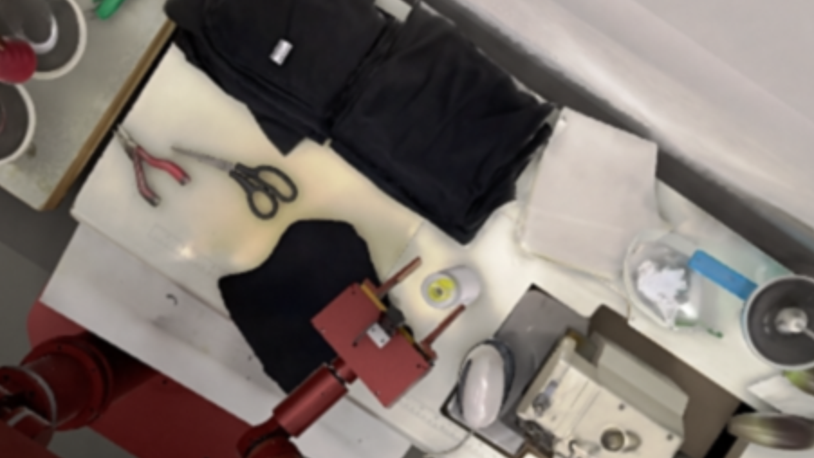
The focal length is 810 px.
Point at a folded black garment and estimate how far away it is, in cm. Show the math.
Location: (466, 134)
Opposite edges: (375, 67), (508, 165)
Apparent size = √((508 - 375)² + (165 - 67)²) = 165 px
Actual size ≈ 21.9 cm
Distance = focal length × actual size / apparent size = 810 × 21.9 / 165 = 107.5 cm
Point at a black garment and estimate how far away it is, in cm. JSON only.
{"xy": [322, 6], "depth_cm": 107.4}
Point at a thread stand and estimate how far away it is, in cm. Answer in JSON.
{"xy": [773, 309], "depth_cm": 101.5}
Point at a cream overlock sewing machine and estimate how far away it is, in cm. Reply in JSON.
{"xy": [555, 374], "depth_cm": 104.0}
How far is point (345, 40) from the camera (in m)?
1.076
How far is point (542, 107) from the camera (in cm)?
107.1
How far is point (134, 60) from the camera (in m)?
1.140
